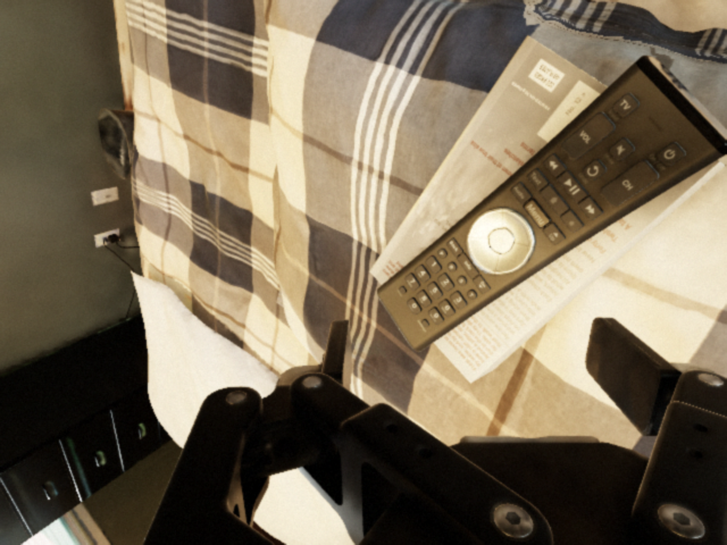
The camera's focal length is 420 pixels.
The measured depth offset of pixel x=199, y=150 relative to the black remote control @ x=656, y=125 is 498 mm.
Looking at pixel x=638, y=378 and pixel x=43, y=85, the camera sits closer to pixel x=638, y=378.
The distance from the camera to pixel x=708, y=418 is 85 mm.
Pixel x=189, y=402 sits 854 mm from the camera.
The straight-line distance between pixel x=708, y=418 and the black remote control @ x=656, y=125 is 130 mm.
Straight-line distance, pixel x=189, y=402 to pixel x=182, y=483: 870 mm.
